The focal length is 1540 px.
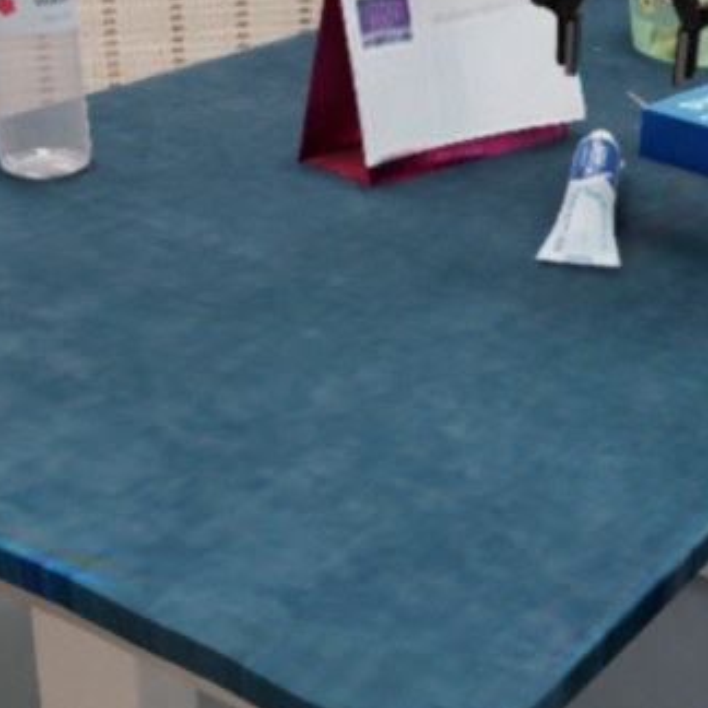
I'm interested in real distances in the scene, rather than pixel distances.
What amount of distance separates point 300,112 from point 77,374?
0.478m

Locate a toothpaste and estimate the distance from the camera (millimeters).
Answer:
(591,210), 1009 millimeters

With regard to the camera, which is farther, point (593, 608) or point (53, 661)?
point (53, 661)

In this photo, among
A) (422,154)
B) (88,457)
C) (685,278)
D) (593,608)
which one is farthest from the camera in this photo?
(422,154)

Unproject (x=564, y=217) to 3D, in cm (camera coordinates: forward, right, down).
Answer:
(100.8, 13.8, -9.0)

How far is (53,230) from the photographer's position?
1014 millimetres

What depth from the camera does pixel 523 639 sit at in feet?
2.029

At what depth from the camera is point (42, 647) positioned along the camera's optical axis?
91.0 cm

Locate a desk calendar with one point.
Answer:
[457,42]

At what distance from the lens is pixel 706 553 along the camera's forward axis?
69.2 centimetres

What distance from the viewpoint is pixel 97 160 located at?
113.7 centimetres

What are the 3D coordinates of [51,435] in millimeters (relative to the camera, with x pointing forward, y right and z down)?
(771, -146, 40)

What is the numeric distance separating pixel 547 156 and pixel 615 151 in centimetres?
8.8

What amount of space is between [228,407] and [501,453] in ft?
0.472

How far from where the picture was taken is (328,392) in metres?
0.813

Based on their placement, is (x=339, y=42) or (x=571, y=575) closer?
(x=571, y=575)

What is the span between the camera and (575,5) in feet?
3.242

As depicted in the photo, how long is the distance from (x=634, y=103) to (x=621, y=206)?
0.254m

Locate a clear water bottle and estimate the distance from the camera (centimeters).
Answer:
(46, 121), 107.6 centimeters

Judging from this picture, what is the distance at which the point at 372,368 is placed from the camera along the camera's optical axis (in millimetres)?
839
